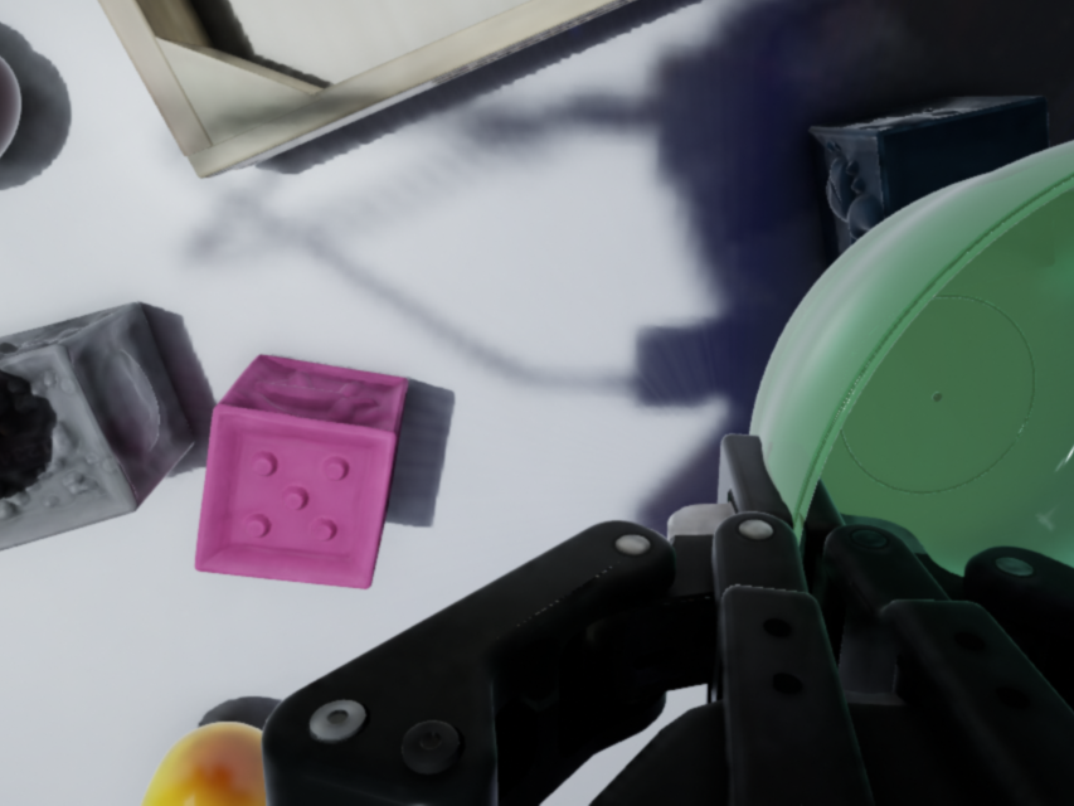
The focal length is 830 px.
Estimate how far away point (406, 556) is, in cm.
32.0
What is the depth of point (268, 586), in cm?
31.6
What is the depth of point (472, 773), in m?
0.08
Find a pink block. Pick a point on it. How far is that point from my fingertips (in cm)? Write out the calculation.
Where the fingertips would meet: at (758, 491), depth ≈ 16.8 cm
Pink block: at (299, 494), depth ≈ 25.2 cm
Ahead = object depth − fingertip depth = 25.2 − 16.8 = 8.4 cm
Right of the fingertips ≈ -12.3 cm
Down from the fingertips ≈ 1.8 cm
Distance = √(ahead² + right² + down²) = √(8.4² + (-12.3)² + 1.8²) = 15.0 cm
